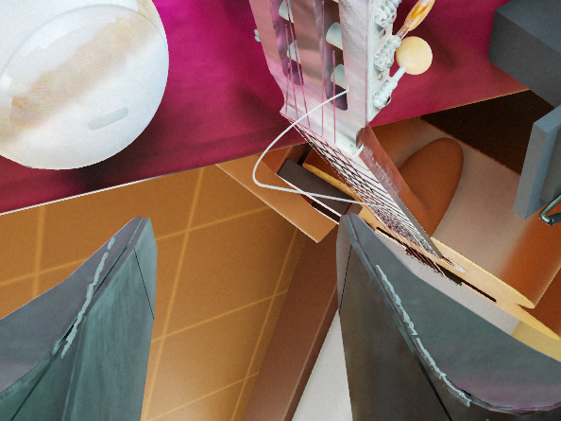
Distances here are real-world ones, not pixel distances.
(1) how far away is the spot at pixel <334, 34> from the spot at pixel <93, 31>
A rough figure will do. Answer in a sentence.
Solution: The distance is about 4 inches.
(2) need distance the white sphere near <4, 39> to the spot at pixel <461, 236>
A rough figure will do. Tell me briefly.
Solution: approx 20 inches
(3) So how far away from us is the white sphere near <4, 39> in this picture? A rough figure will do. Answer in a sentence.
Solution: I'd estimate 13 inches.
(4) The spot at pixel <461, 236> farther than the spot at pixel <90, 408> by? A rough figure will do. Tell me briefly.
Solution: 26 inches.
